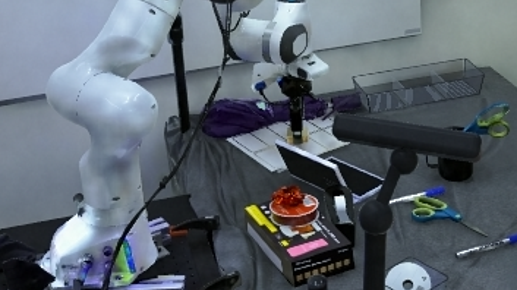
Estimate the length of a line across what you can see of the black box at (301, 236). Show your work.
Physical size ≈ 14.3 cm
Opposite edges: (271, 262), (324, 217)
Size in pixels = √((324 - 271)² + (262 - 217)²) = 70 px
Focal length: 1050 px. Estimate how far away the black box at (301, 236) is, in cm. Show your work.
Distance from the camera = focal length · physical size / size in pixels = 1050 · 14.3 / 70 = 214.5 cm
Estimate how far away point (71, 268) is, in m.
1.960
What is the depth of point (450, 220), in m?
2.210
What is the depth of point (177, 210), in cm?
231.7
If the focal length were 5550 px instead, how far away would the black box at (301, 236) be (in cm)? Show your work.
Distance from the camera = focal length · physical size / size in pixels = 5550 · 14.3 / 70 = 1133.8 cm
